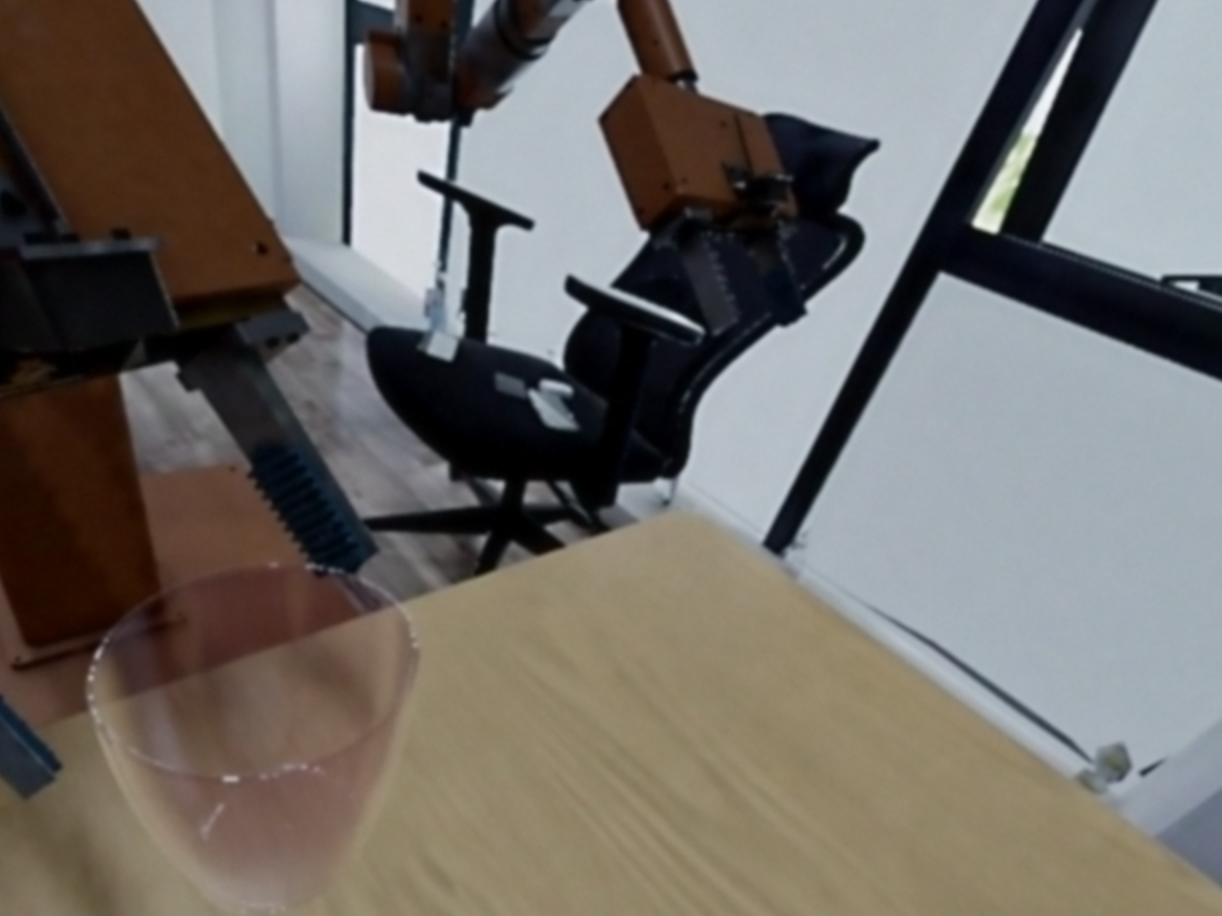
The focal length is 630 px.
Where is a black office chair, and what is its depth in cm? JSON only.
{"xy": [629, 379], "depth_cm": 100.2}
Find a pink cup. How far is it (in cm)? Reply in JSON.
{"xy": [311, 717], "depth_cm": 23.0}
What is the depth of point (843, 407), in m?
1.492
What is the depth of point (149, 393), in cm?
171.2
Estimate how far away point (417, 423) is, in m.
1.022
